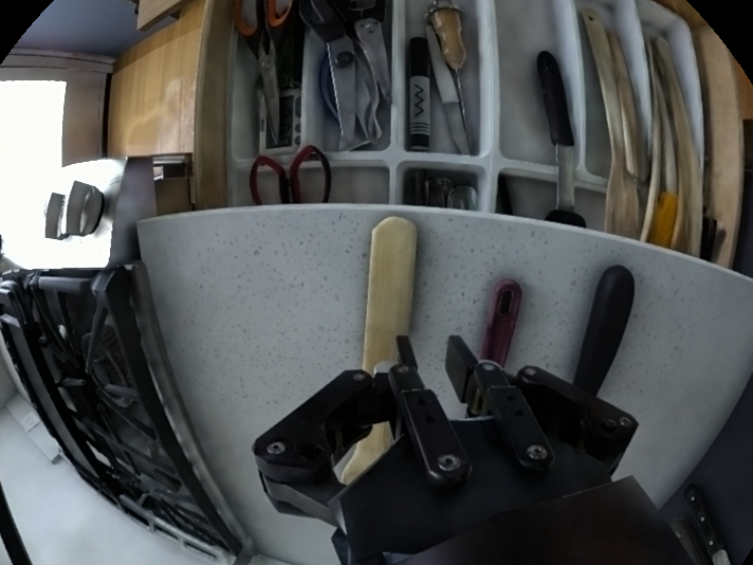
For pointing at the point at <55, 205>, the required shift in the wrist image is up.
To line the gripper up with the black marker at pixel <422, 137>, it should move 2.2 centimeters right and 15.7 centimeters up.
The remaining forward travel before the fingers are even with the dark red handled spatula at pixel <499, 335> is 2.1 centimeters.
Distance from the fingertips to the point at <407, 96>: 27.7 centimeters.
Relative to where the gripper currently aims, the dark red handled spatula at pixel <499, 335> lies 5.4 centimeters right and 0.0 centimeters up.
To face the point at <173, 352> head-on, the arm should shift in its camera frame down.
The black marker at pixel <422, 137> lies ahead of the gripper tips, along the gripper axis, by 16.4 centimeters.
